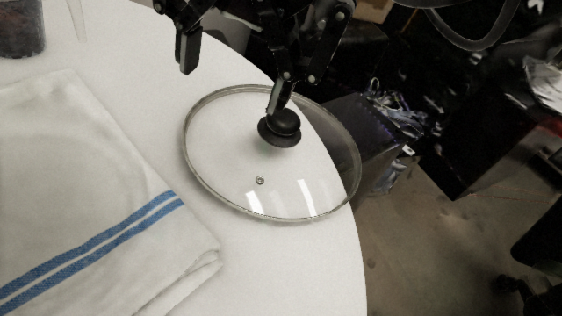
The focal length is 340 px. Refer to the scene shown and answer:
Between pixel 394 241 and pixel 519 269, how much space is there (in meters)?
0.537

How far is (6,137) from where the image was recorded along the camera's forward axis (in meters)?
0.368

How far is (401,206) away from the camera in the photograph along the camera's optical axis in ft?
4.704

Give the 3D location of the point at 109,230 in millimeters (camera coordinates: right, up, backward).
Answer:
(-166, -70, -333)

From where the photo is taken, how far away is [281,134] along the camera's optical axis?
426mm

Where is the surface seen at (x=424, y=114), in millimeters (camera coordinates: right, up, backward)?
(607, 184, -1455)

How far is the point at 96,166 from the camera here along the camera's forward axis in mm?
377

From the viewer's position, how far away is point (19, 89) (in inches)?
16.32

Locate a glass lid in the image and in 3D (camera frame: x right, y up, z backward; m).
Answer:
[235, 147], at (-0.054, 0.012, -0.413)

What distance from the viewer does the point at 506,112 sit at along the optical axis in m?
1.264

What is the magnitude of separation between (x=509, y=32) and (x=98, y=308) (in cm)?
134.9

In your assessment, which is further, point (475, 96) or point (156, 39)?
point (475, 96)

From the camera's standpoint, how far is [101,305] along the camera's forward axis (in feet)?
0.928

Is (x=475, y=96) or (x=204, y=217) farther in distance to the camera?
(x=475, y=96)

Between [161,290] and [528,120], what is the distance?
1355mm

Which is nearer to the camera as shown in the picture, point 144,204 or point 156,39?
point 144,204

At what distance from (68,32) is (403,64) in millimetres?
1311

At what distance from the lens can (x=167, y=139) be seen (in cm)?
43.2
